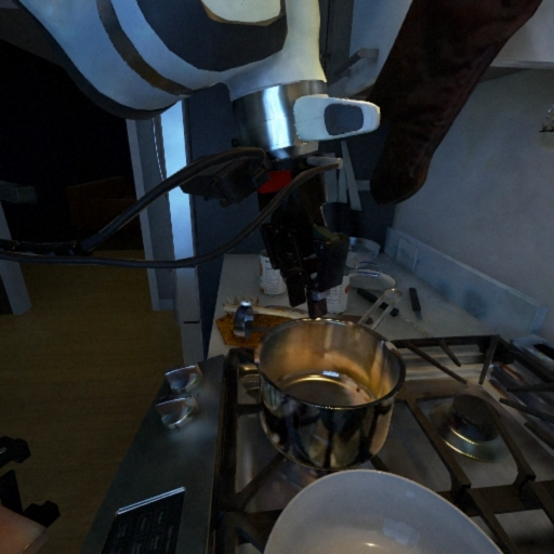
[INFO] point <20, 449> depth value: 38.0 cm
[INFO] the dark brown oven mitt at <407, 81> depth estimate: 42.8 cm
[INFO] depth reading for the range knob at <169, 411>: 44.4 cm
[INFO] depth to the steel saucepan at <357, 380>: 45.5 cm
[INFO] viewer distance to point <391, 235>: 119.8 cm
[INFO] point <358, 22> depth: 67.2 cm
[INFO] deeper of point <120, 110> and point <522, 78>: Point <522, 78>
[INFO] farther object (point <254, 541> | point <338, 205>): Point <338, 205>
